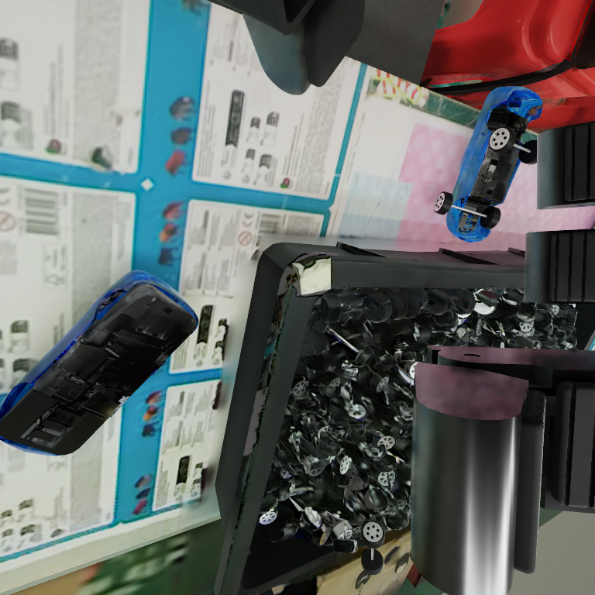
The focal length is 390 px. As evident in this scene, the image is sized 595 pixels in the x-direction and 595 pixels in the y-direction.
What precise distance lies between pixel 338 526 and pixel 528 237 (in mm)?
294

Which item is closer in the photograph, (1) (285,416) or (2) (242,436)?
(2) (242,436)

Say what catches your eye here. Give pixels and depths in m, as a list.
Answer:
- black wheel axle bin [277, 318]: 0.219 m

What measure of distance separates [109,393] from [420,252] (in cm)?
29.4

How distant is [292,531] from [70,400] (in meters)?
0.238

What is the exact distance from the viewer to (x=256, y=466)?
257mm

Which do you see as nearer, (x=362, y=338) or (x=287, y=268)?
(x=287, y=268)

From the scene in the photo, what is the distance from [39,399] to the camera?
8.91 inches

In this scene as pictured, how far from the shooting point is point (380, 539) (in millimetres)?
324

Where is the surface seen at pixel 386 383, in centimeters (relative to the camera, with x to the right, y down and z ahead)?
(8.1, 7.8, 35.4)

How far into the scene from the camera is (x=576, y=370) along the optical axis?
0.065 meters

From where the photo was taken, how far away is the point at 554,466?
0.216 feet

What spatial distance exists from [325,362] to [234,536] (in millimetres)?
149

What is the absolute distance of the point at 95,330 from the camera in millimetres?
225

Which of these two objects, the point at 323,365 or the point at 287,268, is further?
the point at 323,365

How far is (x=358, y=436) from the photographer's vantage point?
0.357 m

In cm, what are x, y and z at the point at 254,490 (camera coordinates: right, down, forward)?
(-3.0, 13.3, 26.8)

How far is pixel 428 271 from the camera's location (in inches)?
10.15
